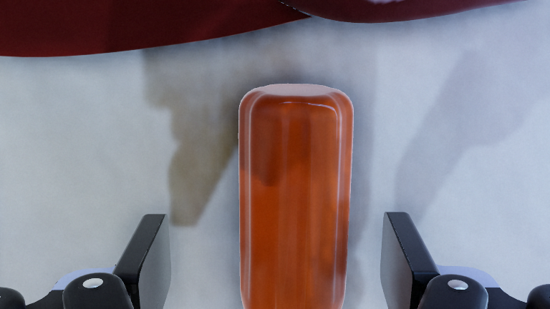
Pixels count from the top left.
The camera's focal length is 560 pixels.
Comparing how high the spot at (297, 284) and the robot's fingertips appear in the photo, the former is lower.
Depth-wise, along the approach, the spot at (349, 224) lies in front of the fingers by 0.2 inches.
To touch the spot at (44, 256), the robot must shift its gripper 2.8 inches left, 0.4 inches down and 0.2 inches forward.
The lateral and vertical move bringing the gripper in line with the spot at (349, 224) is 0.9 inches right and 0.1 inches up.
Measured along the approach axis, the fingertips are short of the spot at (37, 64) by 0.2 inches.
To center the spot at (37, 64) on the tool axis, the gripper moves 2.6 inches left and 2.0 inches up.
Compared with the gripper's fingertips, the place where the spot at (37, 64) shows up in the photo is higher.
